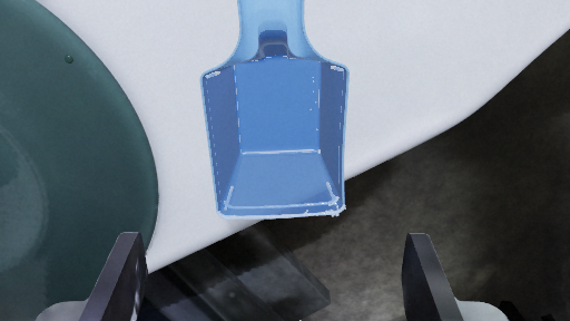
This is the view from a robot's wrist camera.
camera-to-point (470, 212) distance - 145.6 cm
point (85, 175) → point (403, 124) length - 17.4 cm
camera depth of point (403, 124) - 25.2 cm
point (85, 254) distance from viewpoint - 27.8 cm
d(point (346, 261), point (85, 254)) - 135.0 cm
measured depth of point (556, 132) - 131.5 cm
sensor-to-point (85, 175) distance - 24.9 cm
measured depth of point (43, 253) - 27.3 cm
